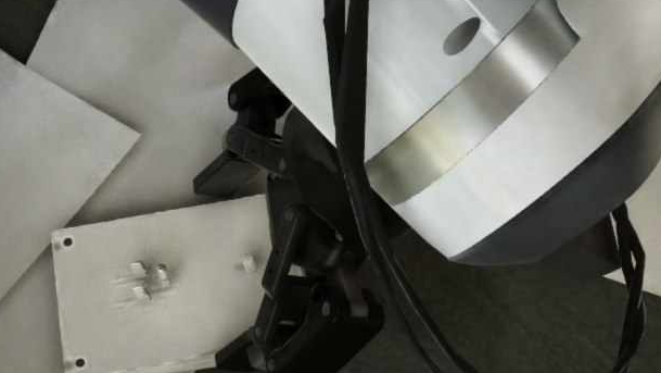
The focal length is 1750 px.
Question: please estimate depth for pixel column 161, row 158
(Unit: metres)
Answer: 0.900

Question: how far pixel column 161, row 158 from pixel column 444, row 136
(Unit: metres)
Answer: 0.368

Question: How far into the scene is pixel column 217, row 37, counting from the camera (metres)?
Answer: 0.933

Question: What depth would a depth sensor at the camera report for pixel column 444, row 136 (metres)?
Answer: 0.553

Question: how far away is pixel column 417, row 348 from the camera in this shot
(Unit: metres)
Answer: 0.532

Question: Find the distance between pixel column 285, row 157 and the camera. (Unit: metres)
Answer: 0.742

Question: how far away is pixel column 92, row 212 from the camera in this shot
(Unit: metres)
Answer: 0.889

